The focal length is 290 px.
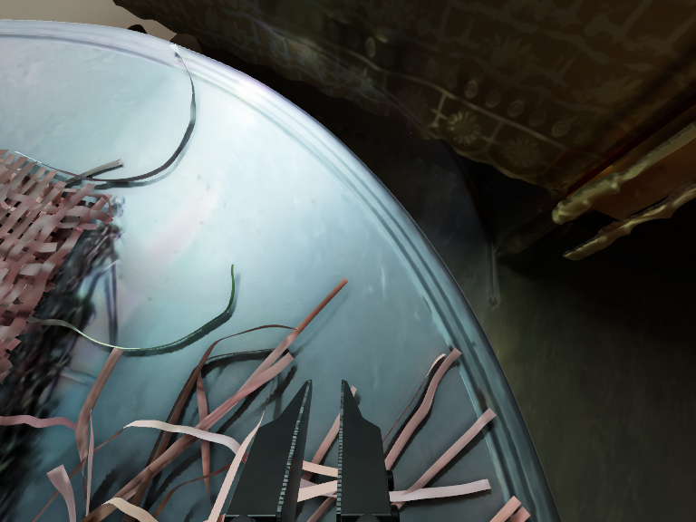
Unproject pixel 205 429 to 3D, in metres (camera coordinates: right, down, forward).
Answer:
(-0.095, 0.112, 0.191)

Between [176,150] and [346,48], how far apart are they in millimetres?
642

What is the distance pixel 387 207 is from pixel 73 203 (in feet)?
0.849

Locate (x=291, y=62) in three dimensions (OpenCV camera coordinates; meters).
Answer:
(-0.164, -0.577, 0.836)

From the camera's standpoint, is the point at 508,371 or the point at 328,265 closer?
the point at 328,265

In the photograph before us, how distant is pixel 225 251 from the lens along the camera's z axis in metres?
0.241

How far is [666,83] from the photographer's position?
1.621 ft

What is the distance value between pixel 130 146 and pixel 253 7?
0.719 metres

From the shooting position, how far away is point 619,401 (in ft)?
3.081

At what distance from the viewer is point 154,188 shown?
259 millimetres

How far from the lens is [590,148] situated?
647 millimetres

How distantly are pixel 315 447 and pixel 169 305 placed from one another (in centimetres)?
15.2

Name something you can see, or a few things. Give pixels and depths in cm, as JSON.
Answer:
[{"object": "thin dark strip", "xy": [186, 140], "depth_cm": 27.3}]

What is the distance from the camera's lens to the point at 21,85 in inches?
11.64

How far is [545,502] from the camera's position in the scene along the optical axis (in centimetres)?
18.5

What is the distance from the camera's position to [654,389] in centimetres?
95.2

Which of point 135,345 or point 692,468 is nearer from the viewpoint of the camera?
point 135,345

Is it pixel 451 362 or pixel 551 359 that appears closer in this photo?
pixel 451 362
